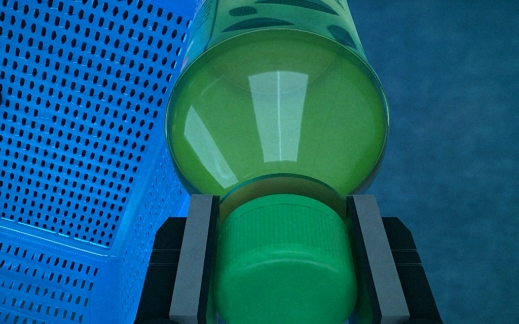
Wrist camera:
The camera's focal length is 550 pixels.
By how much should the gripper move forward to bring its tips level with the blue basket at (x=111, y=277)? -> 10.6 inches
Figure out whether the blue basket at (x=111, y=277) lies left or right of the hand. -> Left
